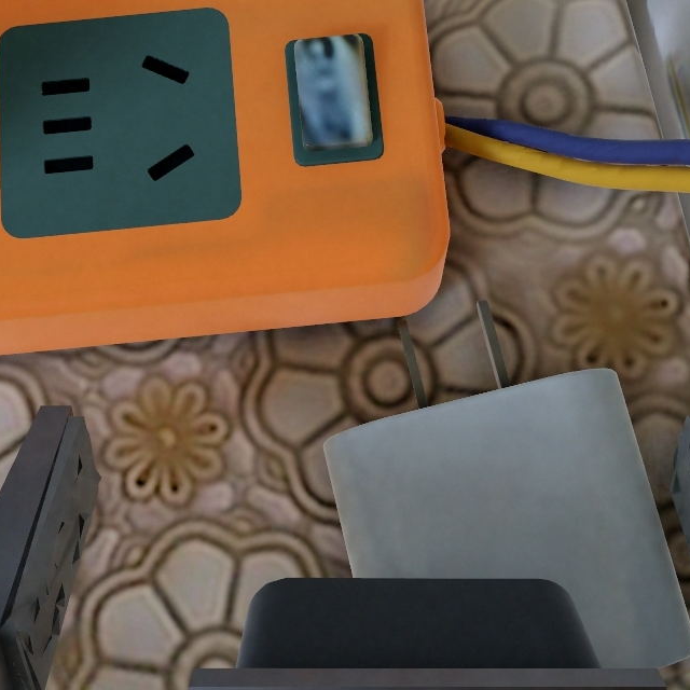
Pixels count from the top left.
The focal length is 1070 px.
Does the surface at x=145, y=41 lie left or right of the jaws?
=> left
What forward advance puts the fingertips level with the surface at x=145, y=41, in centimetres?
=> 4.4 centimetres
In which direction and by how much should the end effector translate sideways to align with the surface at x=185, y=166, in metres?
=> left 0.030 metres
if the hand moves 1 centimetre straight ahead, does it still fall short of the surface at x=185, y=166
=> yes
